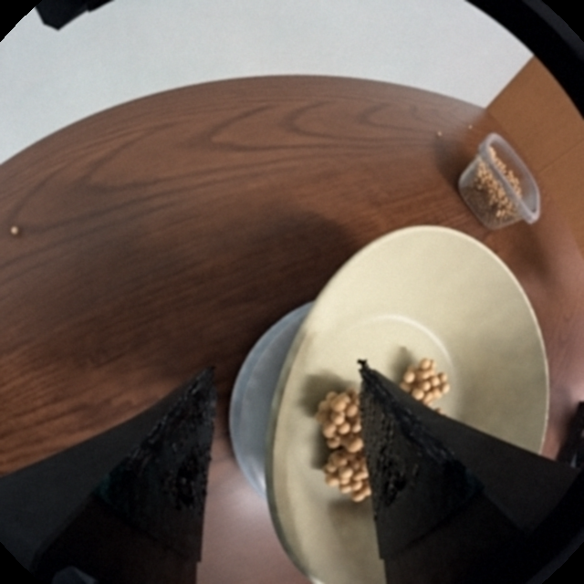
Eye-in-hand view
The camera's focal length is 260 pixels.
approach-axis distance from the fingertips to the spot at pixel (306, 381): 31 mm
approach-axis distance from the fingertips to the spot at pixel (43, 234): 86 mm
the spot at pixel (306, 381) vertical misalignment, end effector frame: down: 29 mm
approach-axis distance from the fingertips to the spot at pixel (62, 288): 65 mm
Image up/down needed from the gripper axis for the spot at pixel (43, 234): up
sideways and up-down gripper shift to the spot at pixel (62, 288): left: 158 mm, up: 10 mm
